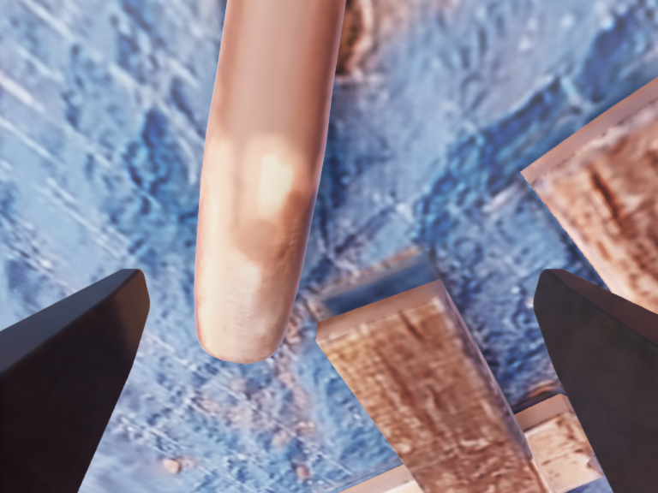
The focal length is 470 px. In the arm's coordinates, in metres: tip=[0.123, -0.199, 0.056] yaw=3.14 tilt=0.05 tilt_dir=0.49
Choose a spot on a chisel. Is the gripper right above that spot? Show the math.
Chisel: pixel (242, 192)
Spot straight below the gripper: (346, 184)
Offset right in the image ≈ -0.026 m
Offset up in the image ≈ 0.013 m
Image right, in the arm's axes = (cos(yaw), sin(yaw)) = (cos(3.14), sin(3.14)) = (-1.000, 0.002)
Image up, in the arm's axes = (-sin(yaw), cos(yaw)) = (-0.002, -1.000)
Move = offset right × image right + offset up × image up = -0.026 × (-1.000, 0.002) + 0.013 × (-0.002, -1.000) = (0.026, -0.013) m
Target = tip + move = (0.123, -0.199) + (0.026, -0.013) = (0.149, -0.212) m
Distance to move = √(0.026² + (-0.013)²) = 0.029 m
Lined up (within 0.02 m)? 0.029 ≥ 0.02, so no
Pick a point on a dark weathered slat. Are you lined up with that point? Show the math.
Dark weathered slat: pixel (441, 381)
Spot straight below the gripper: (346, 184)
Offset right in the image ≈ 0.036 m
Offset up in the image ≈ -0.067 m
Image right, in the arm's axes = (cos(yaw), sin(yaw)) = (cos(3.14), sin(3.14)) = (-1.000, 0.002)
Image up, in the arm's axes = (-sin(yaw), cos(yaw)) = (-0.002, -1.000)
Move = offset right × image right + offset up × image up = 0.036 × (-1.000, 0.002) + (-0.067) × (-0.002, -1.000) = (-0.036, 0.067) m
Target = tip + move = (0.123, -0.199) + (-0.036, 0.067) = (0.087, -0.132) m
Distance to move = √((-0.036)² + 0.067²) = 0.076 m
Lined up (within 0.02 m)? 0.076 ≥ 0.02, so no
